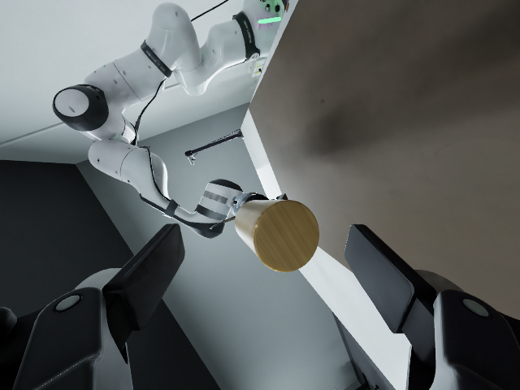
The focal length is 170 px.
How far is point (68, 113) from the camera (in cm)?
39.0
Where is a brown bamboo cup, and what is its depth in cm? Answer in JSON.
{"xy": [270, 239], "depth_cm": 17.9}
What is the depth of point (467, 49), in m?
0.18
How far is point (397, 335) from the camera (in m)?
0.54
